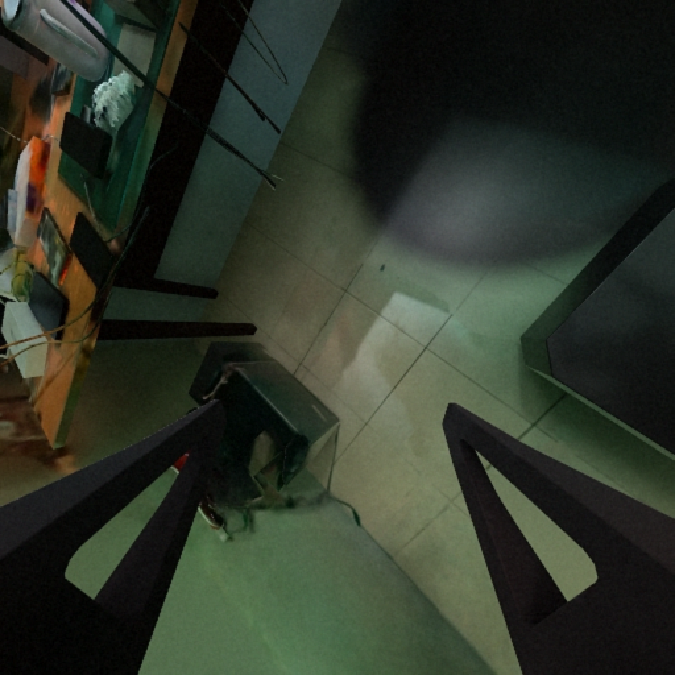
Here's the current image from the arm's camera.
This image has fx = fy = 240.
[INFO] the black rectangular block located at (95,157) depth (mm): 379
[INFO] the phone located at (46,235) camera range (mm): 504
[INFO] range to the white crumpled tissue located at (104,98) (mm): 352
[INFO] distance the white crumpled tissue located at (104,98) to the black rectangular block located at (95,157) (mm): 84
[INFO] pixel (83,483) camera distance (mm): 53
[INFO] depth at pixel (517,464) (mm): 66
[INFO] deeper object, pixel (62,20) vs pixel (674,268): pixel (674,268)
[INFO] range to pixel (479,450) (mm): 82
